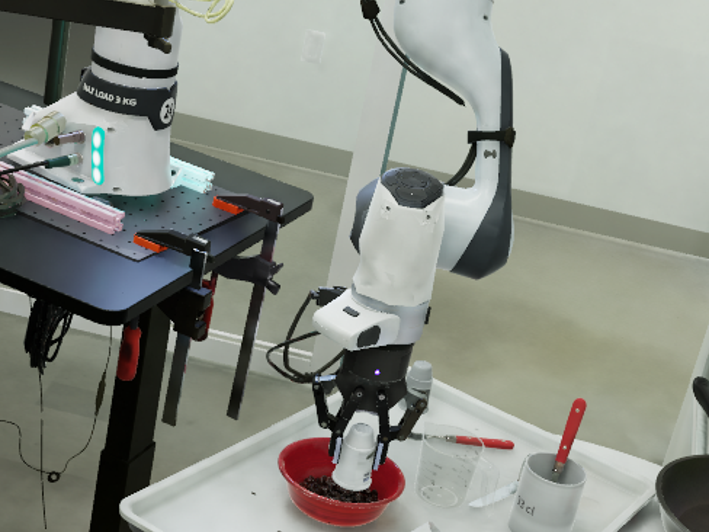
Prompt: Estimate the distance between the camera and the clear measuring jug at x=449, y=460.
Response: 179 cm

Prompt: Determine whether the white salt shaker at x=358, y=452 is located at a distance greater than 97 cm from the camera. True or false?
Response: true

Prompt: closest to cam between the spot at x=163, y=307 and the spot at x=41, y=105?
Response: the spot at x=163, y=307

